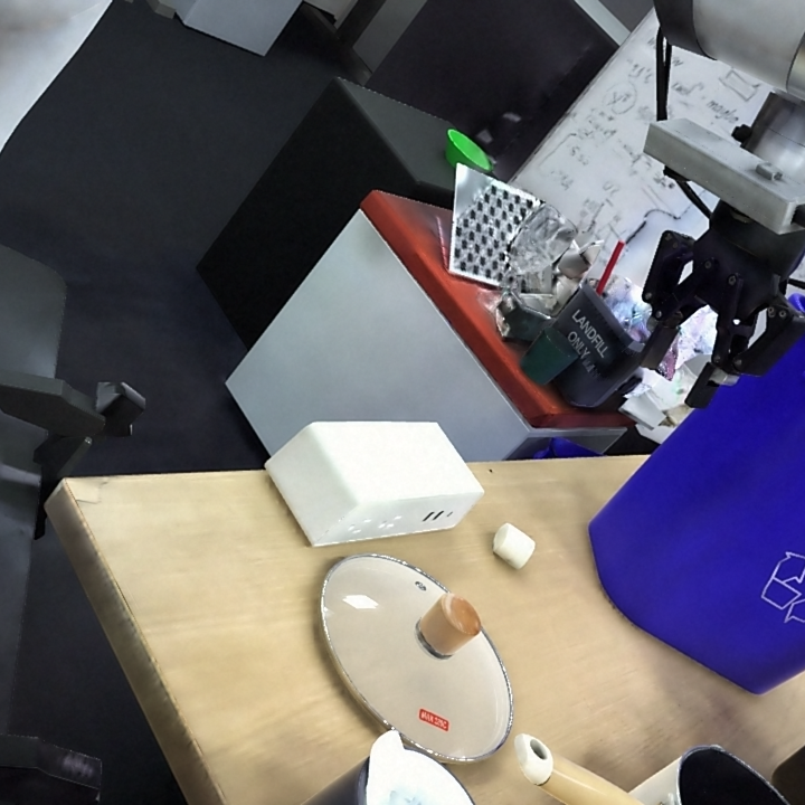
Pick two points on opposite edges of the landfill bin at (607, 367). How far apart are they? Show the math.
Physical size ≈ 16.2 cm
Edges: (561, 311), (617, 388)
Apparent size = √((617 − 561)² + (388 − 311)²) = 95 px
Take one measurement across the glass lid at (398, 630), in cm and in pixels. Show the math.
Physical size ≈ 16.7 cm
Edges: (357, 554), (470, 763)
Apparent size = √((470 − 357)² + (763 − 554)²) = 238 px
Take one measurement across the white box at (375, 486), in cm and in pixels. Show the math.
Physical size ≈ 9.1 cm
Edges: (366, 421), (382, 537)
Apparent size = √((382 − 366)² + (537 − 421)²) = 117 px
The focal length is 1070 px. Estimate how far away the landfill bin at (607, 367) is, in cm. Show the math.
Distance = focal length × physical size ÷ apparent size = 1070 × 16.2 ÷ 95 = 182.5 cm
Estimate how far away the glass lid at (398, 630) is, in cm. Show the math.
Distance = focal length × physical size ÷ apparent size = 1070 × 16.7 ÷ 238 = 75.1 cm
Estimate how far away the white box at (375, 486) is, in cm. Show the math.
Distance = focal length × physical size ÷ apparent size = 1070 × 9.1 ÷ 117 = 83.2 cm
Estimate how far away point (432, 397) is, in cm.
189.6
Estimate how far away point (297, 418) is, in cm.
209.2
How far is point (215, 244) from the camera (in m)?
2.497
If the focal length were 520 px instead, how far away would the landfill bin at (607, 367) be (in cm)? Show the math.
Distance = focal length × physical size ÷ apparent size = 520 × 16.2 ÷ 95 = 88.7 cm
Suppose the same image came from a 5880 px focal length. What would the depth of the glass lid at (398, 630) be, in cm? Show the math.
Distance = focal length × physical size ÷ apparent size = 5880 × 16.7 ÷ 238 = 412.6 cm
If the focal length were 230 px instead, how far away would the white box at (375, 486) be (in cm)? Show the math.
Distance = focal length × physical size ÷ apparent size = 230 × 9.1 ÷ 117 = 17.9 cm
